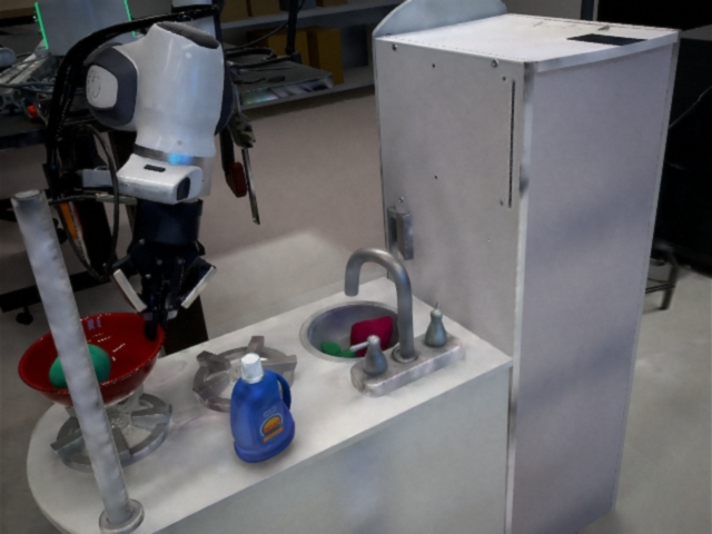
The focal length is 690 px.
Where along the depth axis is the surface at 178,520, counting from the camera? Roughly 0.697 meters
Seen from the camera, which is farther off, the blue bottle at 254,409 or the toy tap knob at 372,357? The toy tap knob
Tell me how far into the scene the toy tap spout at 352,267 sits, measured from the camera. Roughly 0.875 meters
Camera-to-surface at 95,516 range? Roughly 0.709 meters
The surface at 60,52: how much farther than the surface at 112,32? Roughly 0.400 meters
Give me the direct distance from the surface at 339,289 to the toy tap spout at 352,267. Roughly 1.124 meters
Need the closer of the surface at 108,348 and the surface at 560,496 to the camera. The surface at 108,348
